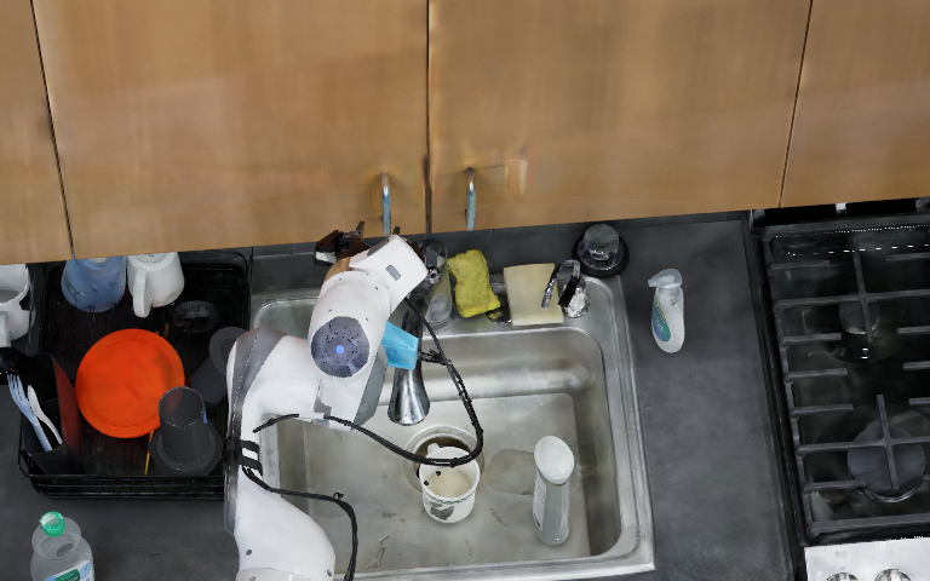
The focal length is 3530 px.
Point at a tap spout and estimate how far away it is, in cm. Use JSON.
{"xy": [411, 387], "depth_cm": 478.3}
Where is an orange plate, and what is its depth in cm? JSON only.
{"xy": [121, 385], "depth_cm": 491.7}
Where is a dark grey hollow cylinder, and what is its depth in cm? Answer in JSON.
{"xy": [178, 436], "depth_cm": 479.8}
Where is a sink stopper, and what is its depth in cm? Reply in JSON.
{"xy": [598, 251], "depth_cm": 507.4}
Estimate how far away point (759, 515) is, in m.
4.910
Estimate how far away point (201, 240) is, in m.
4.511
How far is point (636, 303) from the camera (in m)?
5.084
